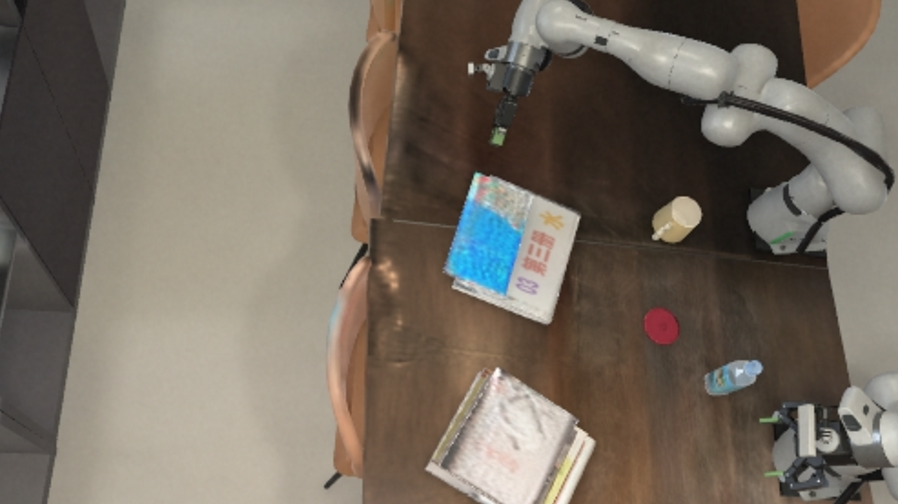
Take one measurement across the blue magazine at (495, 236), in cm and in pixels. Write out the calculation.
Actual span ≈ 15.0 cm
Opposite edges: (459, 225), (520, 244)
Span in pixels = sqrt((520 - 459)^2 + (244 - 225)^2) = 64 px
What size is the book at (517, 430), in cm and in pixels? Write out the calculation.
Actual span ≈ 24.3 cm
Opposite edges: (480, 494), (540, 394)
Span in pixels = sqrt((540 - 480)^2 + (494 - 394)^2) = 117 px
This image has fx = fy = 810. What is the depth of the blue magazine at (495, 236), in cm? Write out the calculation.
Depth = focal length * actual span / span in pixels = 810 * 15.0 / 64 = 189.8 cm
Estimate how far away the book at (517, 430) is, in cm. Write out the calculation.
Depth = focal length * actual span / span in pixels = 810 * 24.3 / 117 = 168.2 cm
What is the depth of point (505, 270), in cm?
184.4
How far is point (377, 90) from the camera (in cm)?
216.0
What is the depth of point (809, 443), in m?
1.27
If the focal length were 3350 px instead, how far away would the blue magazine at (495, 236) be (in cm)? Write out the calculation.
Depth = focal length * actual span / span in pixels = 3350 * 15.0 / 64 = 785.2 cm
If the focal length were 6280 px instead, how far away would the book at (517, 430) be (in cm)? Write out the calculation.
Depth = focal length * actual span / span in pixels = 6280 * 24.3 / 117 = 1304.3 cm
